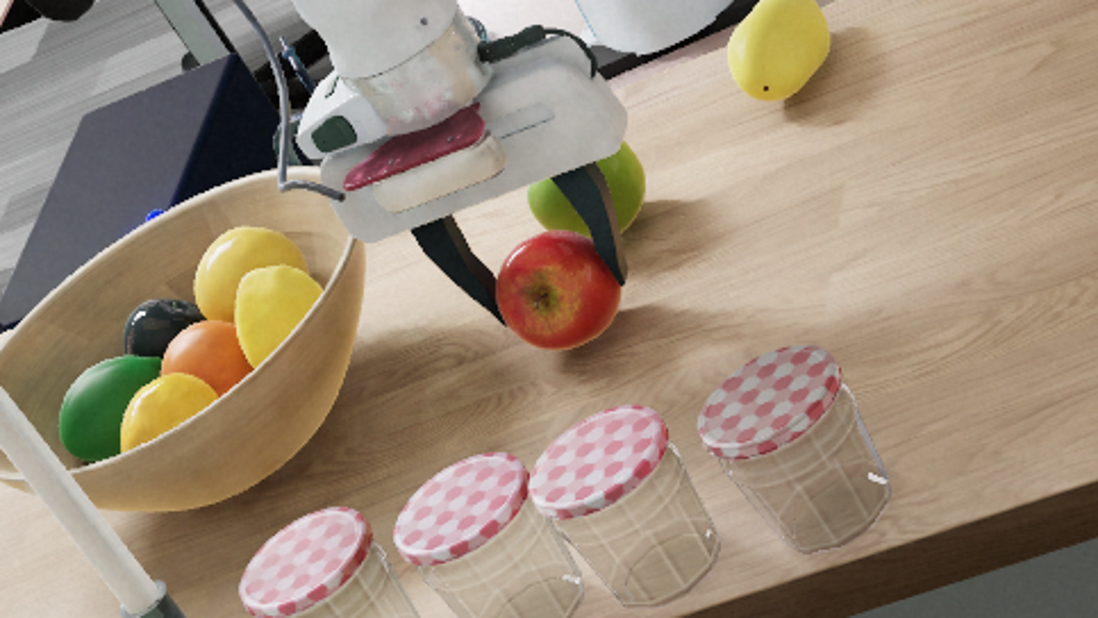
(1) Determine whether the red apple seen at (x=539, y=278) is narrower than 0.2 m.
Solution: Yes.
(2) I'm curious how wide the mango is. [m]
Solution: 0.06 m.
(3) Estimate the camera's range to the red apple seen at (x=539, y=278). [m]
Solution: 2.32 m.
